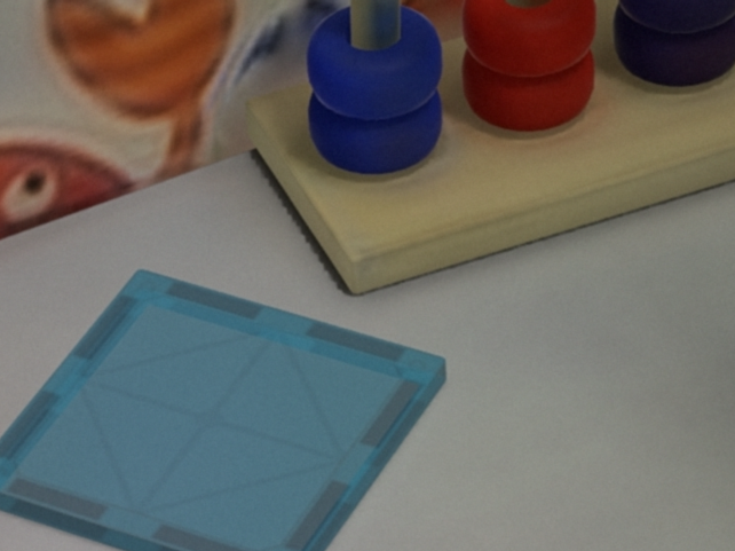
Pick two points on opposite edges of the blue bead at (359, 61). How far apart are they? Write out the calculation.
True size ≈ 3.0 cm
Edge pixels: (306, 63), (442, 60)
Size in pixels = √((442 - 306)² + (63 - 60)²) = 136 px
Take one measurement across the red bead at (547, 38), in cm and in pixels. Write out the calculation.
True size ≈ 2.9 cm
Edge pixels: (463, 38), (594, 38)
Size in pixels = 594 - 463 = 131 px
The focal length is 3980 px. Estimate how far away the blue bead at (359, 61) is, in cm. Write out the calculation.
Distance = focal length × true size / size in pixels = 3980 × 3.0 / 136 = 87.8 cm
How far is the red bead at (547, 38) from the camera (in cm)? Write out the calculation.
Distance = focal length × true size / size in pixels = 3980 × 2.9 / 131 = 88.1 cm
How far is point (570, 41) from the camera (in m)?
0.871
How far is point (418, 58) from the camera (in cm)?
86.4
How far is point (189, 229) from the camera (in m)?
0.888
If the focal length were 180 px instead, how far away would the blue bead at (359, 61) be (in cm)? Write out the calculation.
Distance = focal length × true size / size in pixels = 180 × 3.0 / 136 = 4.0 cm
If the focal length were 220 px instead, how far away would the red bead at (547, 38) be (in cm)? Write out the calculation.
Distance = focal length × true size / size in pixels = 220 × 2.9 / 131 = 4.9 cm
